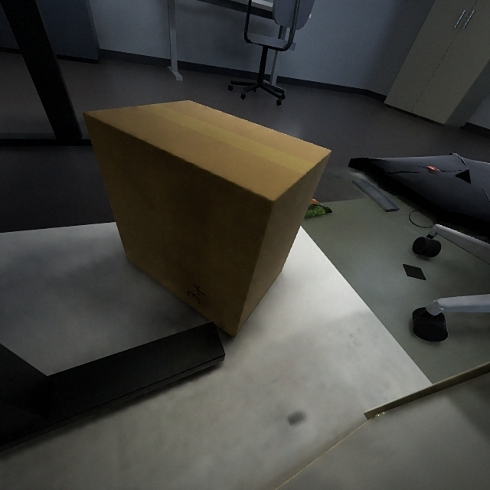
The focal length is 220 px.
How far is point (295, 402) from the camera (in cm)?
38.8
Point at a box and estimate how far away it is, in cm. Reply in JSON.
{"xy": [197, 233], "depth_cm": 33.1}
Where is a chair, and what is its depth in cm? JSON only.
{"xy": [428, 328], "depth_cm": 49.4}
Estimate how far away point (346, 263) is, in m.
0.672
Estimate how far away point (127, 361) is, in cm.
35.9
